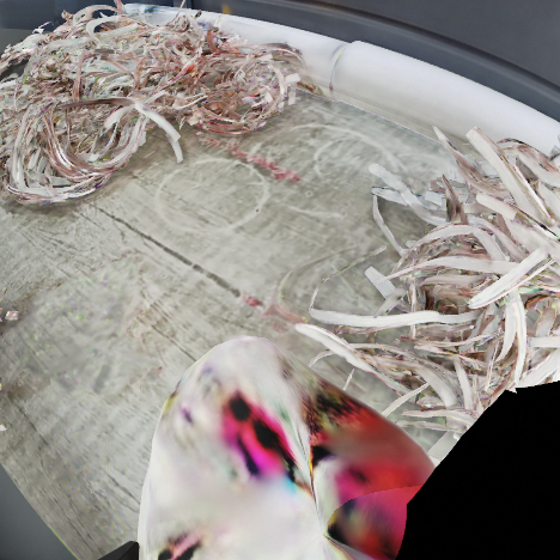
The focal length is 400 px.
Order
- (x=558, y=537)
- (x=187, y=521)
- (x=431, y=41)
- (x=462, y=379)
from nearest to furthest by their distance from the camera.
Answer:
(x=558, y=537)
(x=187, y=521)
(x=462, y=379)
(x=431, y=41)

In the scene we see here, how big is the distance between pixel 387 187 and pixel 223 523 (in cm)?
37.9

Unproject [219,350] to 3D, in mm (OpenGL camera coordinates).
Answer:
(-18, -21, -117)

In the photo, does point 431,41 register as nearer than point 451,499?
No

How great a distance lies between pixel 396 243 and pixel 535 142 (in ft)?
0.712

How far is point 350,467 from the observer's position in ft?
0.276

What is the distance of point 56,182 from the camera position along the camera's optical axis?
1.322ft

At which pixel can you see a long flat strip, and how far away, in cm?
(549, 198), 17.3 cm

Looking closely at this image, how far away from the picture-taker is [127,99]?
0.426m

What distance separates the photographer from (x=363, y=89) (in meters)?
0.460

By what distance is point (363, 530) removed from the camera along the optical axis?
0.078 metres

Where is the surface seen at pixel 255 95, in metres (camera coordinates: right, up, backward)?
(-0.027, 0.217, -0.430)

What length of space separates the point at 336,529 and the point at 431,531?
8.0 centimetres

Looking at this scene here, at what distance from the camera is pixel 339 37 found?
1.659ft

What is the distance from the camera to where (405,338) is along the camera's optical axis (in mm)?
274

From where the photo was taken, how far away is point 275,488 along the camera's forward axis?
0.095 metres

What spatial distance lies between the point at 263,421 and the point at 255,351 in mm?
21

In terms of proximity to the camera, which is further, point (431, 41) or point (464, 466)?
point (431, 41)

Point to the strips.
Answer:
(29, 52)
